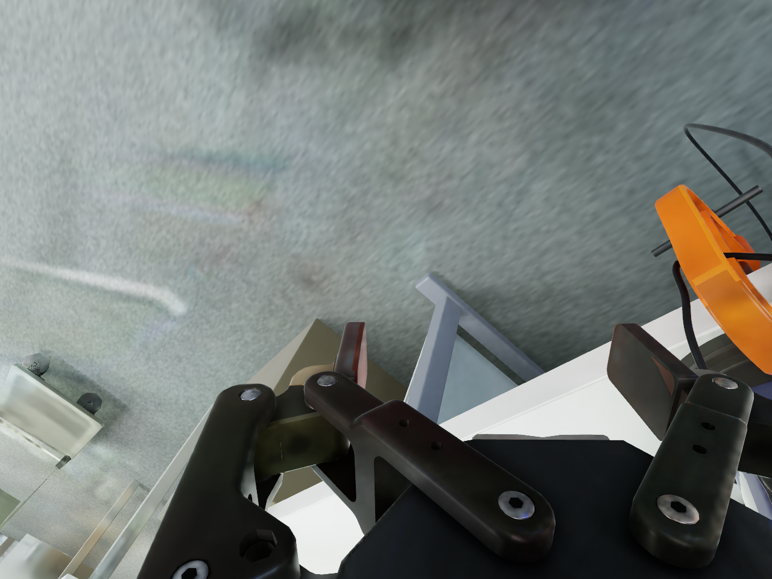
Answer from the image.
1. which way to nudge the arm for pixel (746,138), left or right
Right.
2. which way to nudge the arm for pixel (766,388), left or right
Right.
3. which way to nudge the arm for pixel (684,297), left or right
Right.
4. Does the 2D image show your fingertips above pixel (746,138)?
No.
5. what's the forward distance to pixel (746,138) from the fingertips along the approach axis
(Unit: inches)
11 inches.
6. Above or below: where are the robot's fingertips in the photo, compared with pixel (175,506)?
Above.
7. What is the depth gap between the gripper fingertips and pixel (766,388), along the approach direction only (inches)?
3 inches.
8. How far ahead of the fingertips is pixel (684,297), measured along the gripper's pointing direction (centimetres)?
8 centimetres.
